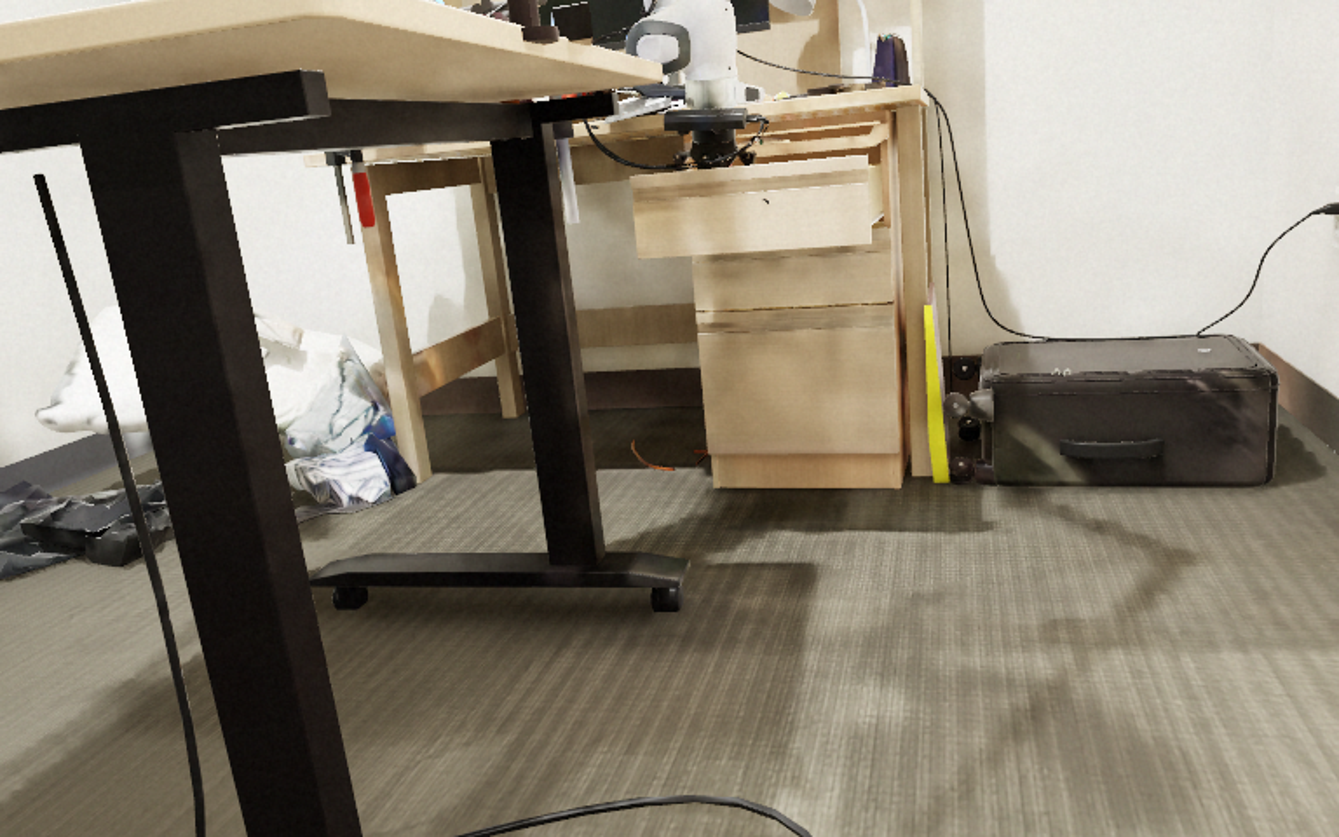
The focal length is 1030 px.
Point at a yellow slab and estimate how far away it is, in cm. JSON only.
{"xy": [937, 405], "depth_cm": 202.1}
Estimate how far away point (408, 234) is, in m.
2.976
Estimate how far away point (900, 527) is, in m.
1.851
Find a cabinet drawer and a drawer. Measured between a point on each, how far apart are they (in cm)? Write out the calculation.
Cabinet drawer: at (834, 210), depth ≈ 161.3 cm
Drawer: at (846, 405), depth ≈ 201.5 cm
Gap in the image plane ≈ 31.4 cm
Depth gap = 201.5 - 161.3 = 40.2 cm
Distance = sqrt(gap in the image plane^2 + depth gap^2) = sqrt(31.4^2 + 40.2^2) = 51.0 cm
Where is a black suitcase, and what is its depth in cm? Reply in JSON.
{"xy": [1099, 417], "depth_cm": 189.6}
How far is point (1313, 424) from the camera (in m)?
2.106
